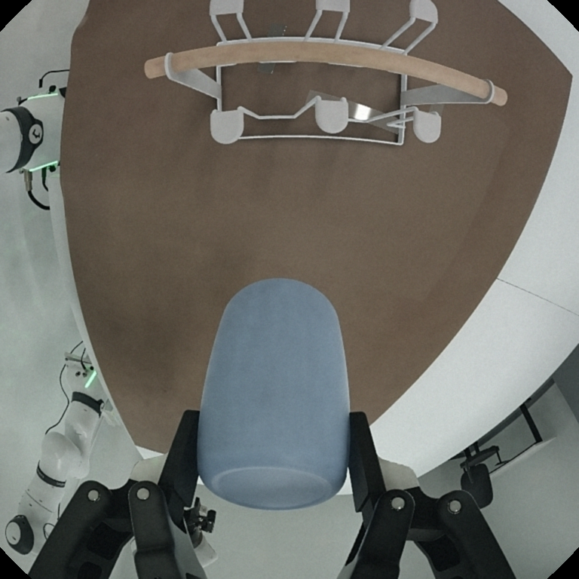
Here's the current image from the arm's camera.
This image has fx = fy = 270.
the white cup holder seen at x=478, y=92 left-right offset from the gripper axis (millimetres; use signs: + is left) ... -137
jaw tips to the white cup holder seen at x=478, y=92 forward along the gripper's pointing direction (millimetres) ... 82
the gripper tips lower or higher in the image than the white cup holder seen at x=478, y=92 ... lower
